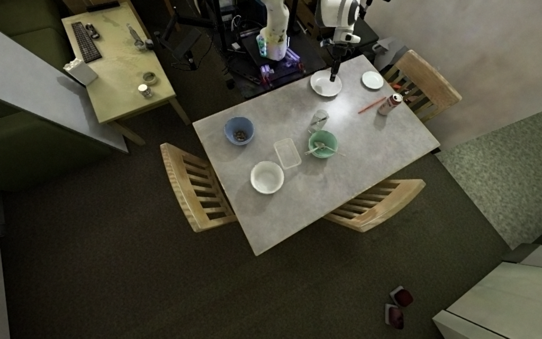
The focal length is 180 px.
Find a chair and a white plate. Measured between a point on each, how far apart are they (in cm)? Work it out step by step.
Chair: at (403, 198), depth ≈ 78.9 cm
White plate: at (317, 78), depth ≈ 110.6 cm
Gap across the image ≈ 76.0 cm
Depth gap = 110.6 - 78.9 = 31.7 cm
Distance = √(gap across the image² + depth gap²) = √(76.0² + 31.7²) = 82.3 cm
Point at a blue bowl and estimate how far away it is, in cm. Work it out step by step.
Location: (229, 130)
Edge pixels: (226, 123), (252, 136)
Size in pixels = √((252 - 226)² + (136 - 123)²) = 29 px
Physical size ≈ 15.2 cm
Distance from the camera = focal length · physical size / size in pixels = 180 · 15.2 / 29 = 94.3 cm
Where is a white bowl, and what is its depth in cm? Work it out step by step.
Location: (267, 180)
Edge pixels: (249, 177), (283, 177)
Size in pixels = 283 - 249 = 34 px
Physical size ≈ 15.8 cm
Distance from the camera = focal length · physical size / size in pixels = 180 · 15.8 / 34 = 83.6 cm
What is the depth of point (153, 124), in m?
1.762
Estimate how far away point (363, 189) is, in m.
0.917
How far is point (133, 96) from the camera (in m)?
1.352
